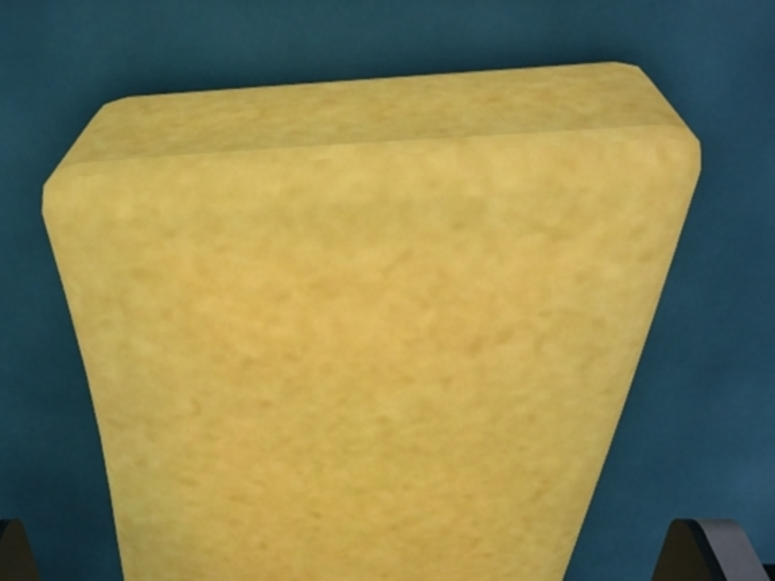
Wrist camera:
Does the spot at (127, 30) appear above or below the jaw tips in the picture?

Above

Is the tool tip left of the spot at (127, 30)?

Nope

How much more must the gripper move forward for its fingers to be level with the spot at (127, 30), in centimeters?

3.4 centimeters

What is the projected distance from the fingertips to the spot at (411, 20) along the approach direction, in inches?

1.3 inches

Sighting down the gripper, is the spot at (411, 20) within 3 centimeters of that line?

Nope

